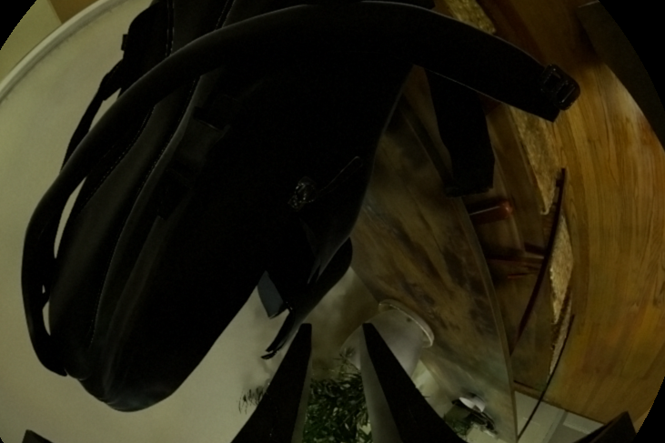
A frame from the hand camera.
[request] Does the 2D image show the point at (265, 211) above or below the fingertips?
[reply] Above
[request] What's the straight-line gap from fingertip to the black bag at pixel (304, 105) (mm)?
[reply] 98mm
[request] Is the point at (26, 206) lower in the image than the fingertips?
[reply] No
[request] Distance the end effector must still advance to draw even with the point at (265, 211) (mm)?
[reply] 31mm
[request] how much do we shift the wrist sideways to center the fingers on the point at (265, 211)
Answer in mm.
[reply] Left 29mm
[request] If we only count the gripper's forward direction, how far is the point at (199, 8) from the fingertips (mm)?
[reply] 164mm
